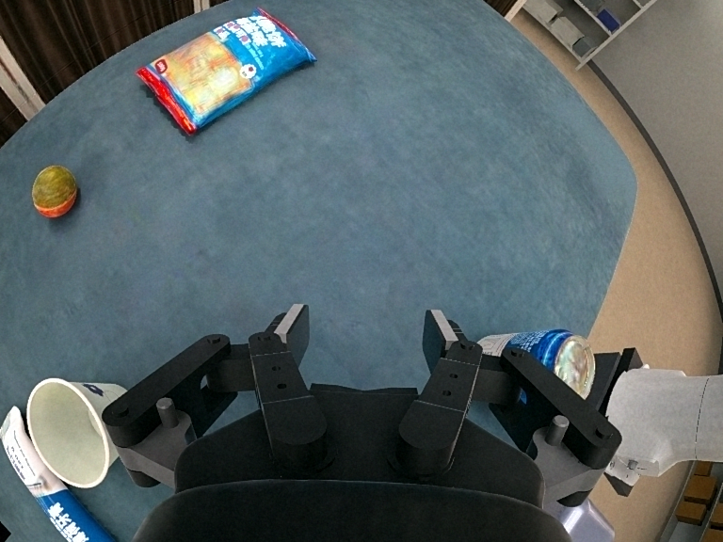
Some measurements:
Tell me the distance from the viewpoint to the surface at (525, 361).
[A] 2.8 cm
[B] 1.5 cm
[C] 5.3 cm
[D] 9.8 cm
[D]
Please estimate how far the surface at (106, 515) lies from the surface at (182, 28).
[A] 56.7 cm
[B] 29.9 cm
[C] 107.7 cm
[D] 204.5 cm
[A]
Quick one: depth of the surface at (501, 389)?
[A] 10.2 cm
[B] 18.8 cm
[A]
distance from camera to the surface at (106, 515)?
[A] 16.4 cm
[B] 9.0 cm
[A]
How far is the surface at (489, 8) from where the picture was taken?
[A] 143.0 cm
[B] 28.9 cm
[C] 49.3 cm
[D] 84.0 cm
[C]
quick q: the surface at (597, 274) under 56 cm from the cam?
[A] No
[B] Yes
[B]
